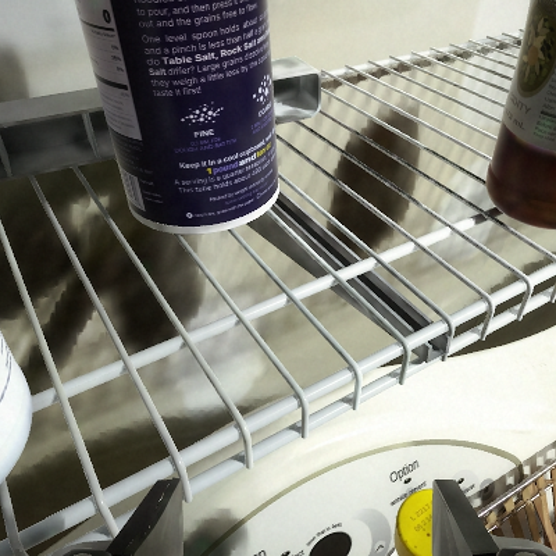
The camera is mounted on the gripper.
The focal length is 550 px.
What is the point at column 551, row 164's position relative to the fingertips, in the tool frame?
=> Right by 116 mm, then up by 112 mm, then forward by 121 mm.
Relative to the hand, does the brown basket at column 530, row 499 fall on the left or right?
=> Right.
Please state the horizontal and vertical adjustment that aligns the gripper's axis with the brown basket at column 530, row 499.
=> Right by 162 mm, then down by 114 mm.
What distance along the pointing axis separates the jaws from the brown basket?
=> 256 mm.
